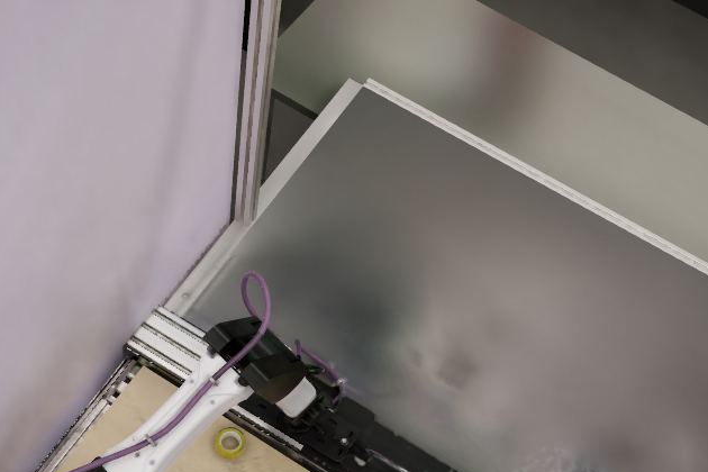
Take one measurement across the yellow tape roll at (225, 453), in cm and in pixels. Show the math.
Physical size ≈ 5.1 cm
Opposite edges: (230, 427), (230, 459)
Size in the image = 459 − 427 = 32 px
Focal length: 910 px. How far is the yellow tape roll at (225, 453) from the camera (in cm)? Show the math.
Depth = focal length × physical size ÷ size in the image = 910 × 5.1 ÷ 32 = 145.0 cm
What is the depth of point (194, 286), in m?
1.55
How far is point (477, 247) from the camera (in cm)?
167.6
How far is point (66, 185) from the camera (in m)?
1.02
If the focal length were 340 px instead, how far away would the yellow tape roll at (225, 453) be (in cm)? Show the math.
Depth = focal length × physical size ÷ size in the image = 340 × 5.1 ÷ 32 = 54.2 cm
